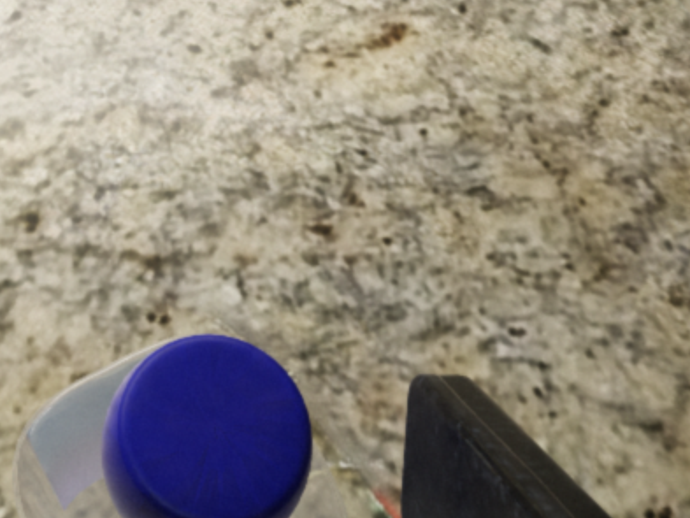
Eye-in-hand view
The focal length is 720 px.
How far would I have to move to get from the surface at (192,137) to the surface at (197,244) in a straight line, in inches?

2 in

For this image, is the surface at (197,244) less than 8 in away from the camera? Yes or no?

no

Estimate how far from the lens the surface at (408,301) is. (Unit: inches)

13 in

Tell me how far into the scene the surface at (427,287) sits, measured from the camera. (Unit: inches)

13 in

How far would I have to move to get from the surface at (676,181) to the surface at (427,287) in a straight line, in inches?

5 in

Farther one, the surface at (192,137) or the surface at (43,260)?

the surface at (192,137)

